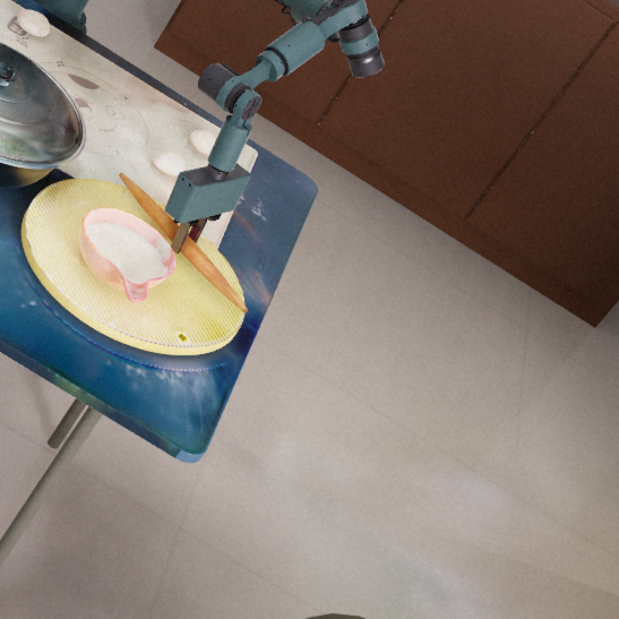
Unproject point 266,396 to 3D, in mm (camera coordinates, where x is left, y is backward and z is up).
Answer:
(104, -4299, -211)

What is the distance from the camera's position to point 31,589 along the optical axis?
342.4 cm

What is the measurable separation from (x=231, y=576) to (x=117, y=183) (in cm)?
102.6

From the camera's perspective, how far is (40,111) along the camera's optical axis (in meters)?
2.911

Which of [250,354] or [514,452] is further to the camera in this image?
[514,452]

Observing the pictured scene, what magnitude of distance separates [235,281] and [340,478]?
1.257 m

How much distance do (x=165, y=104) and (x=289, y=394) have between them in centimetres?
113.6

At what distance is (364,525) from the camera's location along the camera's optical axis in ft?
13.566

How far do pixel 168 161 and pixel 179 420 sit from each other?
0.653 metres

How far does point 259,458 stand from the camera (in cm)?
410.6

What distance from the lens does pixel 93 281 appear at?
2843 millimetres

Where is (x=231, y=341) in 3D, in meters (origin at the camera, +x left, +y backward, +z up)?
(0.130, -2.963, -0.053)

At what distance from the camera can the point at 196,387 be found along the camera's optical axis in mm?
2818

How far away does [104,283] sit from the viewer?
2.856 metres

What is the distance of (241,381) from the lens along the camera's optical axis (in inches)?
168.83

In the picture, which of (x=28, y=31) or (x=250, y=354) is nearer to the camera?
(x=28, y=31)

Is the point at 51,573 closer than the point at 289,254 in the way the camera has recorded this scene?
No

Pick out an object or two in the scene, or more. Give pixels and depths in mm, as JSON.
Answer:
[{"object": "brown wooden rolling pin", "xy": [190, 250], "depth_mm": 2987}, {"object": "pink flour bowl", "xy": [111, 235], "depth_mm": 2894}, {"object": "large lidded pot", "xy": [3, 177], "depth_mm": 2866}]
